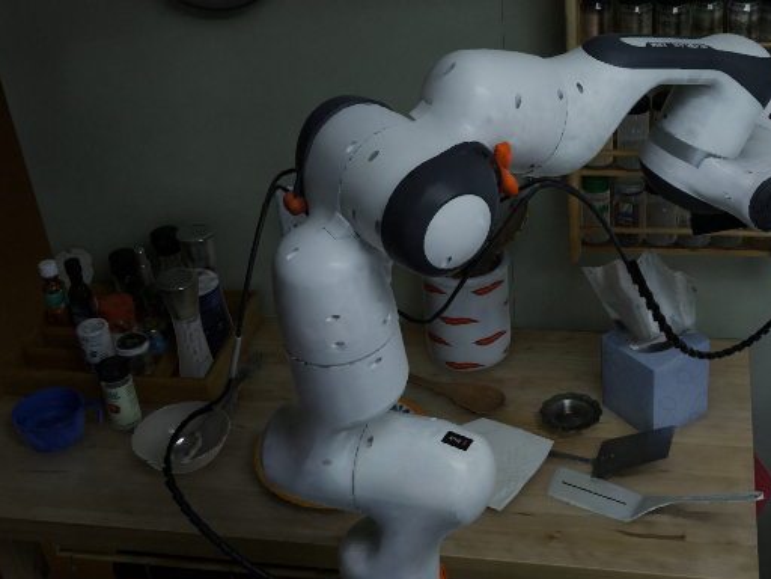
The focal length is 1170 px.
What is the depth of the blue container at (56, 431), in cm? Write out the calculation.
Real span ≈ 11.6 cm
Opposite edges: (20, 435), (92, 399)
Apparent span = √((92 - 20)² + (435 - 399)²) = 80 px
Depth = focal length · real span / apparent span = 1170 · 11.6 / 80 = 169.7 cm
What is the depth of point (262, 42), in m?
1.779
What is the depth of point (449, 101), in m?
1.004
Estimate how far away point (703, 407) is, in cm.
174.2
